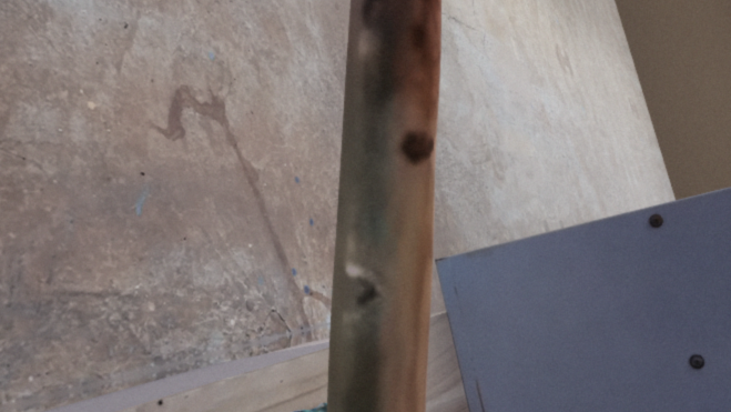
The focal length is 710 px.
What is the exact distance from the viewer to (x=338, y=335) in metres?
0.140

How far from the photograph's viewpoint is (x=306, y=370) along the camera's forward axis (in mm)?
680

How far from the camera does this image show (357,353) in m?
0.136

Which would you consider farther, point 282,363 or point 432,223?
point 282,363

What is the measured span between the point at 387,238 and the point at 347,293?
0.013 metres

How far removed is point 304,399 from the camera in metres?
0.667

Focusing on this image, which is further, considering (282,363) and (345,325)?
(282,363)

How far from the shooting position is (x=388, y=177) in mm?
136

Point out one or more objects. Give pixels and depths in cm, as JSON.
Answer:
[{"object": "wooden stick", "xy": [399, 153], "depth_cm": 13.6}]

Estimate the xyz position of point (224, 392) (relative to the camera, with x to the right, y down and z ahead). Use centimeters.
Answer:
(-11.5, 15.2, 58.4)

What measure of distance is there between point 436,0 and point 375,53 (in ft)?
0.056

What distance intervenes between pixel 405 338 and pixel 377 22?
61mm

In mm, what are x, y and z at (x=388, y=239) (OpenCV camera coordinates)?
(4, 6, 136)

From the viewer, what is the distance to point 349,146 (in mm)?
141

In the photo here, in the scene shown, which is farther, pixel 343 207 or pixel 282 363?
pixel 282 363

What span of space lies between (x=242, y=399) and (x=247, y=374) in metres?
0.022

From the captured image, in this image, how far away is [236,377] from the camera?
600 mm

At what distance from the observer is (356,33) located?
14.1 centimetres
